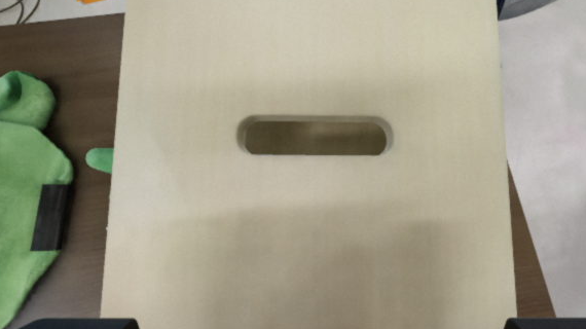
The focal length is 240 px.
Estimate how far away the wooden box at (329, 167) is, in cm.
9.0
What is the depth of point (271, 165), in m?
0.09
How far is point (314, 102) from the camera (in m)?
0.09
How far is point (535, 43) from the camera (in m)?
1.08
